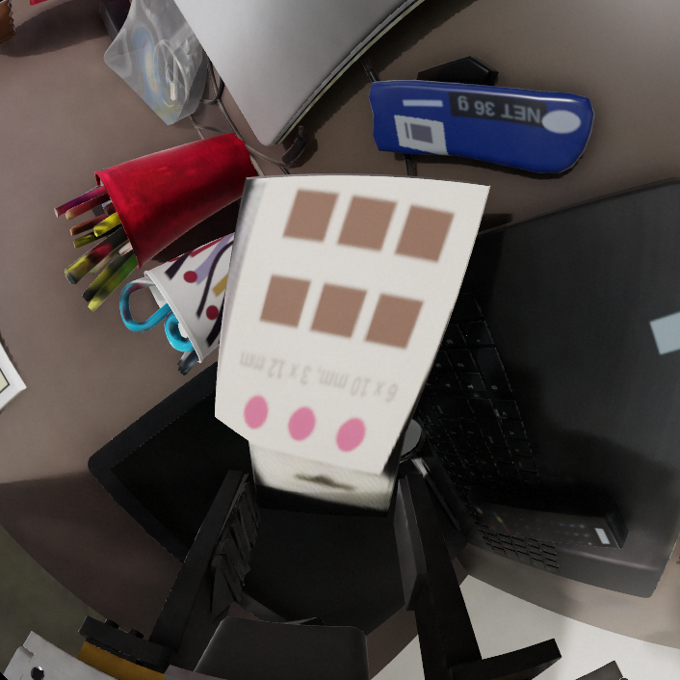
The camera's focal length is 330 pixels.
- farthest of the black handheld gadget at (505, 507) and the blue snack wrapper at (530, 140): The black handheld gadget
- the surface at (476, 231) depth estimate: 9.0 centimeters
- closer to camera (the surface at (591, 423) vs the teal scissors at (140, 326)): The surface at (591, 423)
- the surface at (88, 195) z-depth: 16.3 centimeters
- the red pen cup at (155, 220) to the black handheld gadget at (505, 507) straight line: 34.3 centimeters
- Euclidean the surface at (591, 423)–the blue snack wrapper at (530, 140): 14.4 centimeters
